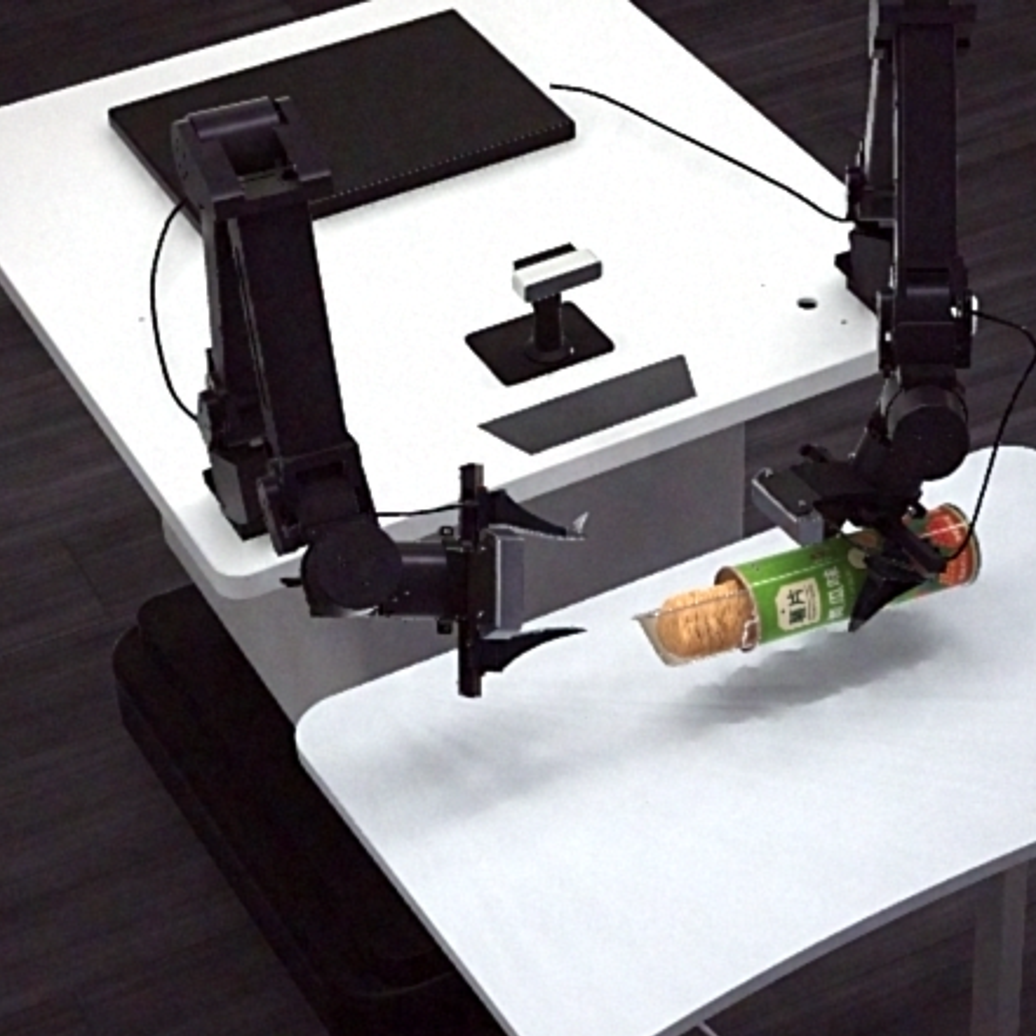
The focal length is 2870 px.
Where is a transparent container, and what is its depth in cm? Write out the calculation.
Pixel: (698, 630)
Endpoints: (687, 594), (706, 659)
Size in the image = sqrt((706 - 687)**2 + (659 - 594)**2) = 68 px
Actual size ~ 5.2 cm
Depth = focal length * actual size / size in the image = 2870 * 5.2 / 68 = 219.5 cm
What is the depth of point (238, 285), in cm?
210.5
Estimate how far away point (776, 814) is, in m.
2.134
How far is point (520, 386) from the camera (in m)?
2.449
